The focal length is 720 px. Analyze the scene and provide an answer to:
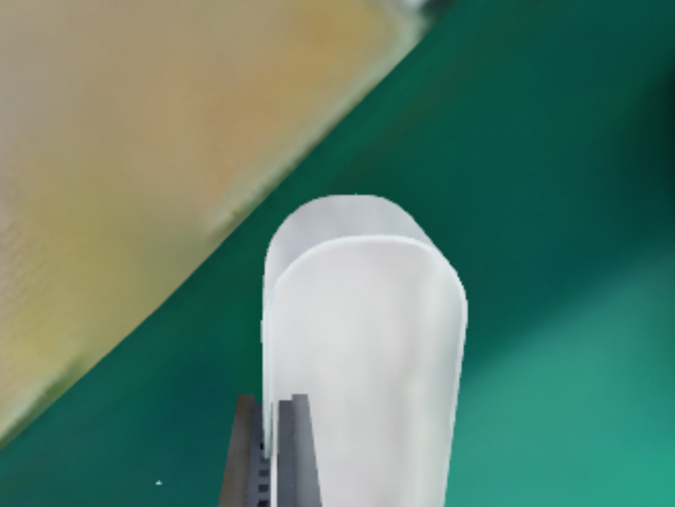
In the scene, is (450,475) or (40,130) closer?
(40,130)

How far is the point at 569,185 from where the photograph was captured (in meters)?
0.211

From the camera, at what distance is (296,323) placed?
16.6 cm

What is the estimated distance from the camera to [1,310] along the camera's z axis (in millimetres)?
230

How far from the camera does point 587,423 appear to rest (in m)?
0.245

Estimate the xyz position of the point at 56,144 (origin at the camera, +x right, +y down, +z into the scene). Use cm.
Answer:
(-8.2, -3.2, 20.2)

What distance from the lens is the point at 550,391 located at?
24.1cm

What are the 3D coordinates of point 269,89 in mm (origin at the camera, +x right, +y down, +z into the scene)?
(-19, -44, 189)

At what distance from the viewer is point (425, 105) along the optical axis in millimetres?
206

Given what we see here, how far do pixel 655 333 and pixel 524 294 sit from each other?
0.134ft

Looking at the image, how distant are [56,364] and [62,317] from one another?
1.9cm

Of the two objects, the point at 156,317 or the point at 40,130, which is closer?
the point at 40,130

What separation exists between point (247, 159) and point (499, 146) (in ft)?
0.238

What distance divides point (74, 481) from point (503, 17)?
0.769 feet

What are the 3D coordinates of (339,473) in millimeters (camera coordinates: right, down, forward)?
(0, 57, 191)

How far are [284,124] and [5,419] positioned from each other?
0.496 feet

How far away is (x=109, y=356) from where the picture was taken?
0.257 metres

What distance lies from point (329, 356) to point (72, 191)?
9.5 cm

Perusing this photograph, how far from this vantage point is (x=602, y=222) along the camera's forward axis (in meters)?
0.215

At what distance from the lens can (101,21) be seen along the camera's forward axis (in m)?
0.186
